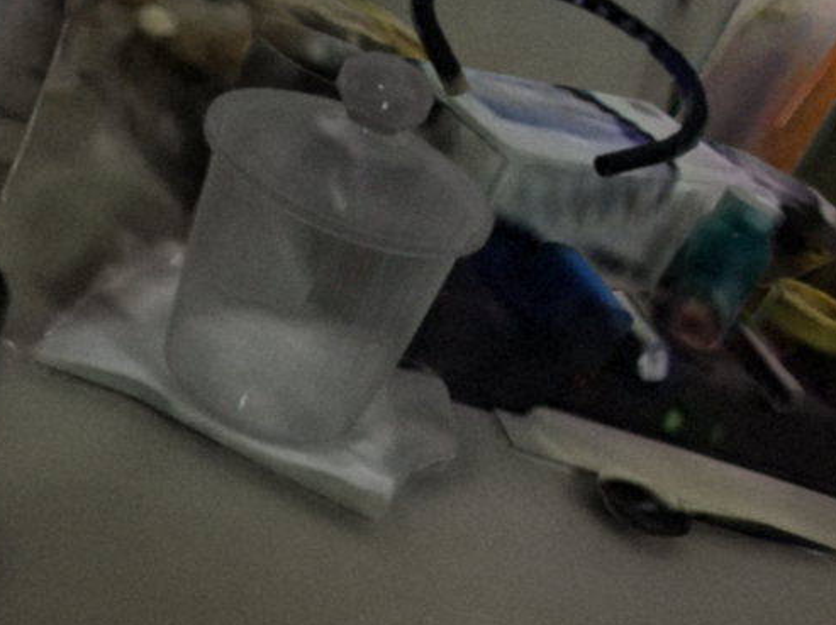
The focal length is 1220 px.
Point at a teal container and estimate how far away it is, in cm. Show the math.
Position in the image: (723, 259)
Edge pixels: (676, 335), (759, 196)
Span in the image = √((759 - 676)² + (335 - 196)²) = 162 px
Real span ≈ 6.6 cm
Distance = focal length × real span / span in the image = 1220 × 6.6 / 162 = 49.7 cm
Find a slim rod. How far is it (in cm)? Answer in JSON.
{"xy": [767, 370], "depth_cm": 48.6}
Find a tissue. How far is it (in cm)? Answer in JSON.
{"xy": [411, 417], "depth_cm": 39.5}
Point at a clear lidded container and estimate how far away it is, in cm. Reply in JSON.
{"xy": [382, 188], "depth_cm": 32.4}
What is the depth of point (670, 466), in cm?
46.4
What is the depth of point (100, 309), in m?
0.374
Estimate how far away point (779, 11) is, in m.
1.090
